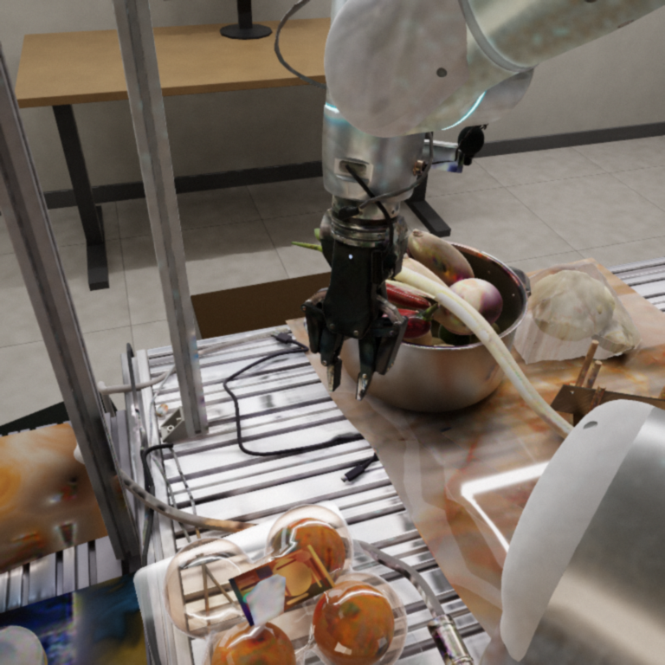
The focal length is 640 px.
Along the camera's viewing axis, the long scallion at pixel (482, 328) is 80.2 centimetres out.
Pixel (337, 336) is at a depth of 72.8 centimetres.
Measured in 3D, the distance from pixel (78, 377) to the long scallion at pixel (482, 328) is 47.3 centimetres.
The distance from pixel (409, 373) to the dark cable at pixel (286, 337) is 23.8 centimetres.
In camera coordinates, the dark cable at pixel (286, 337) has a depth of 100.4 centimetres.
